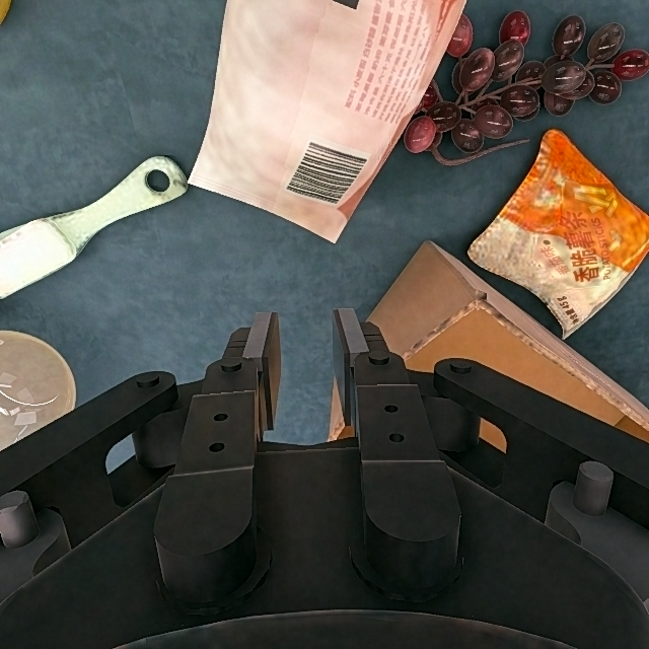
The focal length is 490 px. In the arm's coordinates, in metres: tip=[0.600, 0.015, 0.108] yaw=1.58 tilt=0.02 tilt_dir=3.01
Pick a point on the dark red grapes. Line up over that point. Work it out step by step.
Dark red grapes: at (427, 130)
Spot straight below the gripper: (302, 236)
Gap right in the picture ≈ 0.078 m
Gap up in the picture ≈ 0.066 m
Picture right, in the arm's axes = (cos(yaw), sin(yaw)) = (cos(1.58), sin(1.58)) = (-0.009, 1.000)
Picture up, in the arm's axes = (-sin(yaw), cos(yaw)) = (-1.000, -0.009)
Move = gap right × picture right + gap up × picture up = 0.078 × (-0.009, 1.000) + 0.066 × (-1.000, -0.009) = (-0.067, 0.077) m
New position = tip + move = (0.600, 0.015) + (-0.067, 0.077) = (0.533, 0.092) m
Length of the move = √((-0.067)² + 0.077²) = 0.102 m
Lined up before moving (within 0.02 m)? 0.102 ≥ 0.02, so no
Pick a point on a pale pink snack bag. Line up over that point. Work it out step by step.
Pale pink snack bag: at (310, 83)
Spot straight below the gripper: (302, 236)
Gap right in the picture ≈ 0.007 m
Gap up in the picture ≈ 0.086 m
Picture right, in the arm's axes = (cos(yaw), sin(yaw)) = (cos(1.58), sin(1.58)) = (-0.009, 1.000)
Picture up, in the arm's axes = (-sin(yaw), cos(yaw)) = (-1.000, -0.009)
Move = gap right × picture right + gap up × picture up = 0.007 × (-0.009, 1.000) + 0.086 × (-1.000, -0.009) = (-0.086, 0.006) m
New position = tip + move = (0.600, 0.015) + (-0.086, 0.006) = (0.514, 0.021) m
Length of the move = √((-0.086)² + 0.006²) = 0.086 m
Lined up before moving (within 0.02 m)? 0.086 ≥ 0.02, so no
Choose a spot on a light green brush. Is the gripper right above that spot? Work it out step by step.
Light green brush: at (30, 260)
Spot straight below the gripper: (302, 236)
Gap right in the picture ≈ -0.179 m
Gap up in the picture ≈ -0.004 m
Picture right, in the arm's axes = (cos(yaw), sin(yaw)) = (cos(1.58), sin(1.58)) = (-0.009, 1.000)
Picture up, in the arm's axes = (-sin(yaw), cos(yaw)) = (-1.000, -0.009)
Move = gap right × picture right + gap up × picture up = -0.179 × (-0.009, 1.000) + (-0.004) × (-1.000, -0.009) = (0.006, -0.179) m
New position = tip + move = (0.600, 0.015) + (0.006, -0.179) = (0.606, -0.164) m
Length of the move = √(0.006² + (-0.179)²) = 0.179 m
Lined up (within 0.02 m)? 0.179 ≥ 0.02, so no
